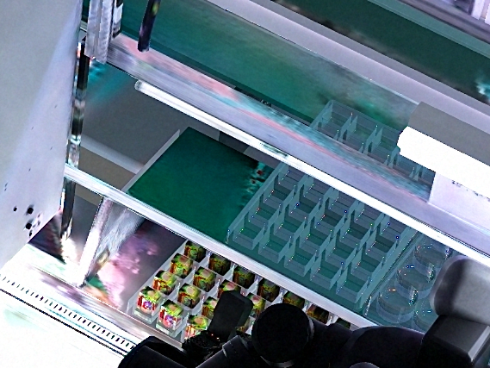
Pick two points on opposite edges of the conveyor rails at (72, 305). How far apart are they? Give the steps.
Physical size ≈ 6.0 cm
Edge pixels: (64, 322), (81, 290)
Size in pixels = sqrt((81 - 64)^2 + (322 - 290)^2) = 36 px
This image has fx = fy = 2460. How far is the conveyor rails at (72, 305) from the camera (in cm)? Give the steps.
Distance from the camera = focal length * physical size / size in pixels = 2460 * 6.0 / 36 = 410.0 cm
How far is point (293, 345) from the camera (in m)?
3.358
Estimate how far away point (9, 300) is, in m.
4.194
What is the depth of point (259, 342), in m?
3.368
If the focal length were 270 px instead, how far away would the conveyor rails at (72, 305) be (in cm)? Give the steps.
Distance from the camera = focal length * physical size / size in pixels = 270 * 6.0 / 36 = 45.0 cm
